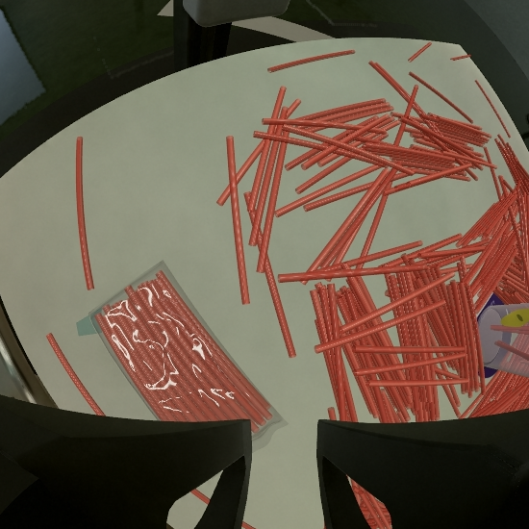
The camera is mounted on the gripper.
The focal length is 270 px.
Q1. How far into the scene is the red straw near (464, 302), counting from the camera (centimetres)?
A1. 21.1 cm.

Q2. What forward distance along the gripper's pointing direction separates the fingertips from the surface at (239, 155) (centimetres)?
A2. 10.5 cm.

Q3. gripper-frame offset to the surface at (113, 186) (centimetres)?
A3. Left by 12.8 cm / up by 12.8 cm / forward by 7.9 cm.

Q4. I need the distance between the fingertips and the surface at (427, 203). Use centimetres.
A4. 26.0 cm.

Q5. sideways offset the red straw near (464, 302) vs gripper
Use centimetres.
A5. Right by 15.9 cm.

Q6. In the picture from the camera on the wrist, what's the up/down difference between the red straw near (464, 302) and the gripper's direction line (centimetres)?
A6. Up by 4.2 cm.

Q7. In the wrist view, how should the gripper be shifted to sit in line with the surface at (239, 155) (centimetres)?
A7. Left by 3.6 cm / up by 15.8 cm.

